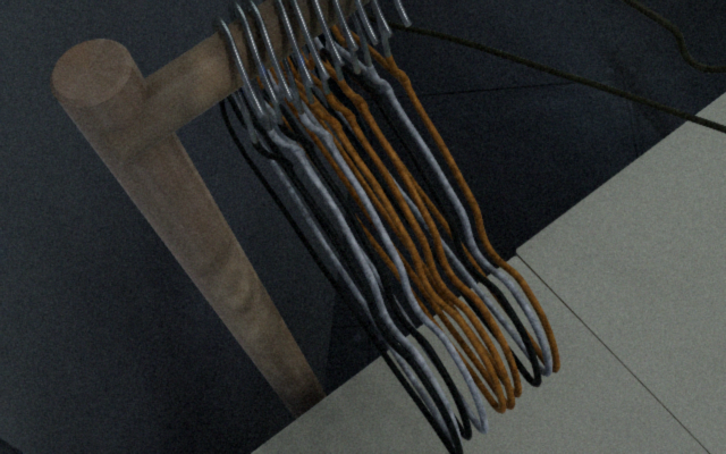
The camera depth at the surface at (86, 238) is 26.5 inches.
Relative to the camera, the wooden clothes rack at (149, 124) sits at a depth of 13.2 inches.
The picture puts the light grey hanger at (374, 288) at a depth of 16.4 inches.
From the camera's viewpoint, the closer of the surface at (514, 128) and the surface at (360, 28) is the surface at (360, 28).
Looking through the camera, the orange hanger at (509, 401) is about 16.8 inches away.
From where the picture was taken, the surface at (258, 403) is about 43.0 inches away.
